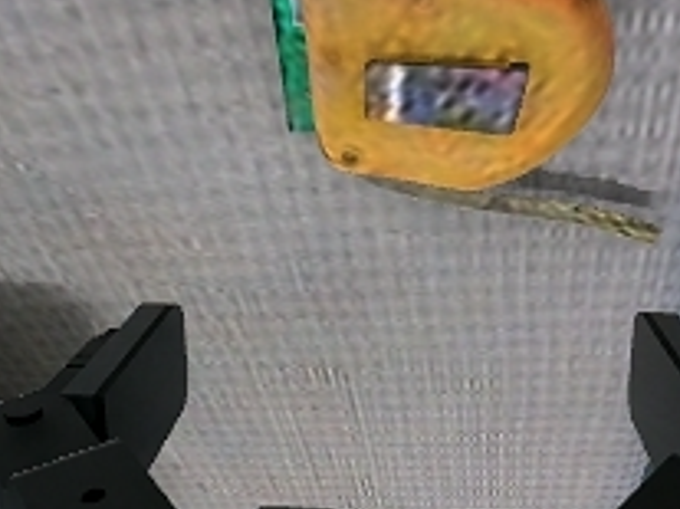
Camera-to-spot at x=520, y=415 range?
Options: 35 cm | 18 cm | 68 cm | 133 cm
35 cm
How far into the scene is the orange tape measure at x=491, y=1, counting from the camera?
Options: 15 cm | 2 cm | 4 cm | 8 cm
15 cm
Estimate depth: the spot at x=326, y=353.
Options: 56 cm | 32 cm
32 cm
Which is the more distant of the spot at x=64, y=165 and the spot at x=573, y=408?
Options: the spot at x=573, y=408 | the spot at x=64, y=165
the spot at x=573, y=408
